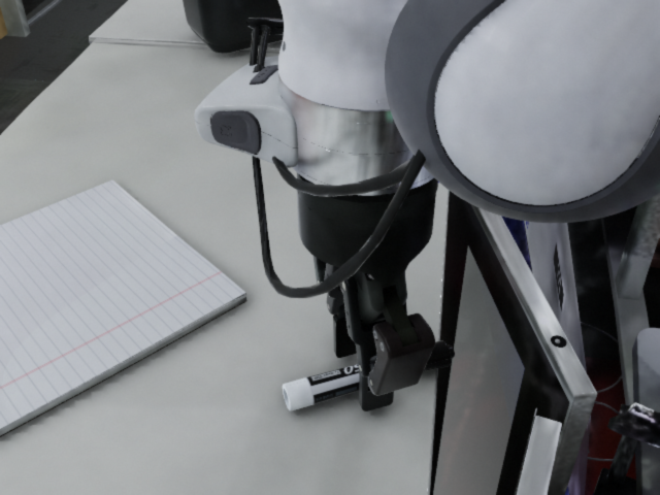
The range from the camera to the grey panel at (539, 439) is five hundred fifty-five millimetres.
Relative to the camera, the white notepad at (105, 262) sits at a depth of six hundred seven millimetres.
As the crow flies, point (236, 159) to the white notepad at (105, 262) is one hundred eighty-seven millimetres.
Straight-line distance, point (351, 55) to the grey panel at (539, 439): three hundred fifty-four millimetres.
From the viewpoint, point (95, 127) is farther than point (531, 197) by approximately five hundred fifty-nine millimetres.
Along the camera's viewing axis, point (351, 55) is three hundred twenty-two millimetres out.
